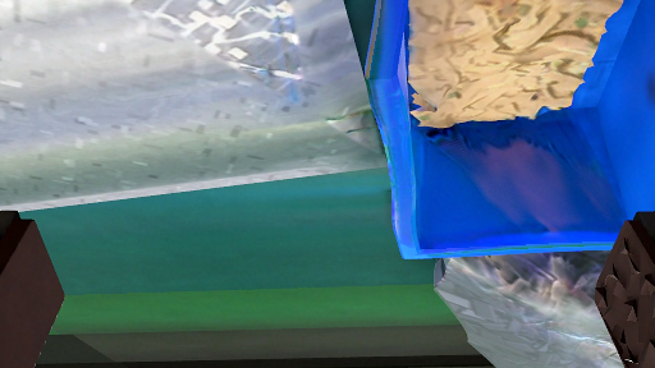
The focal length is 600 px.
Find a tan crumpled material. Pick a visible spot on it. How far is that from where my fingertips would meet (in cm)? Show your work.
Where the fingertips would meet: pixel (326, 259), depth ≈ 10.2 cm
Tan crumpled material: pixel (488, 37), depth ≈ 22.5 cm
Ahead = object depth − fingertip depth = 22.5 − 10.2 = 12.3 cm
Right of the fingertips ≈ 6.0 cm
Down from the fingertips ≈ -6.8 cm
Straight-line distance = √(ahead² + right² + down²) = √(12.3² + 6.0² + (-6.8)²) = 15.3 cm
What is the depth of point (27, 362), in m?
0.09
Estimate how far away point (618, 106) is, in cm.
25.2
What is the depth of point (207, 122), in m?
0.28
